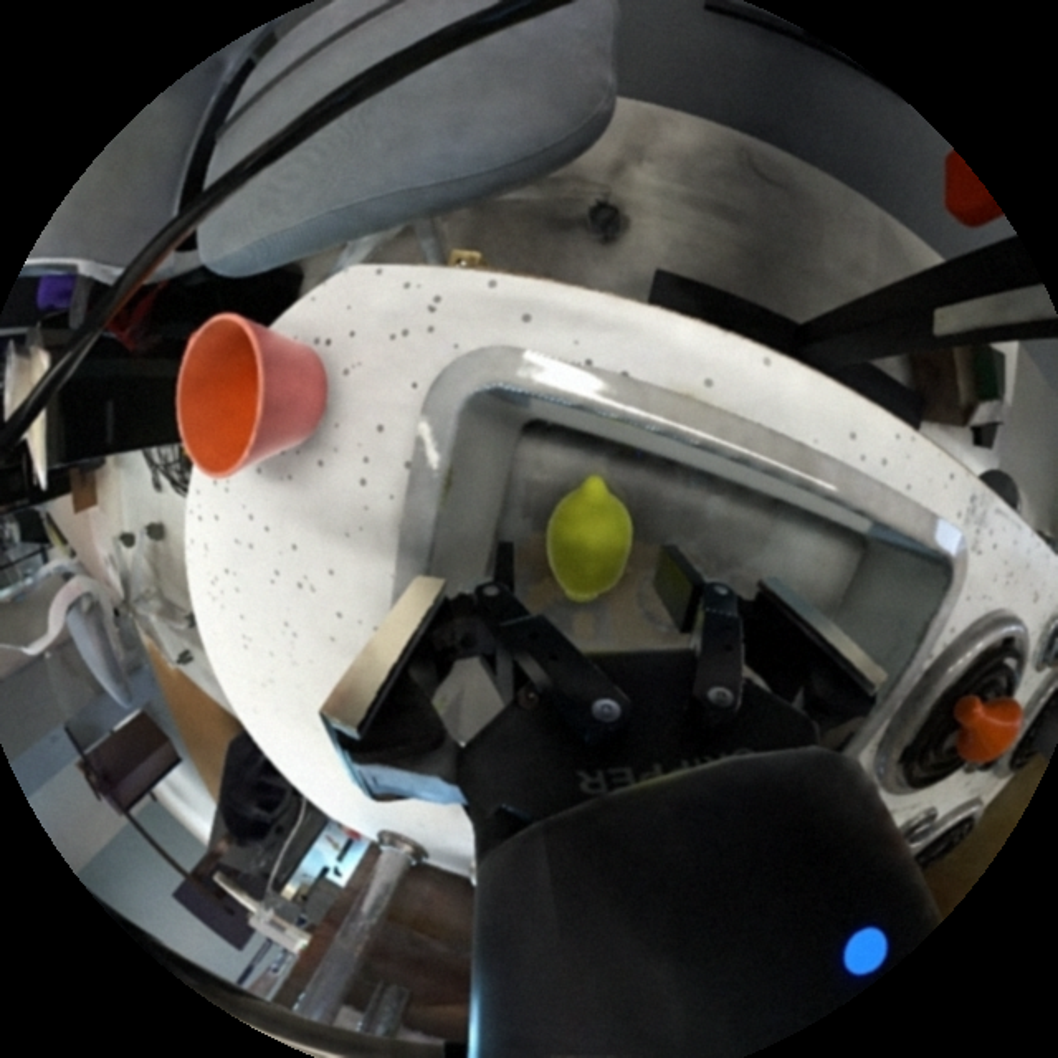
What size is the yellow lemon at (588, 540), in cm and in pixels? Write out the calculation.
Real size ≈ 4.3 cm
Edges: (552, 571), (626, 510)
Size in the image = √((626 − 552)² + (571 − 510)²) = 96 px
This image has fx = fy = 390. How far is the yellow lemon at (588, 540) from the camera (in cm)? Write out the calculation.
Distance = focal length × real size ÷ size in the image = 390 × 4.3 ÷ 96 = 17.5 cm
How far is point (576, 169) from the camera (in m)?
0.514
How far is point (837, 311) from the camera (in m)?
0.363
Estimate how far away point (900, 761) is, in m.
0.117
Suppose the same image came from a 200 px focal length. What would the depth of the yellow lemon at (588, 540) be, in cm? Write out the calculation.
Distance = focal length × real size ÷ size in the image = 200 × 4.3 ÷ 96 = 9.0 cm
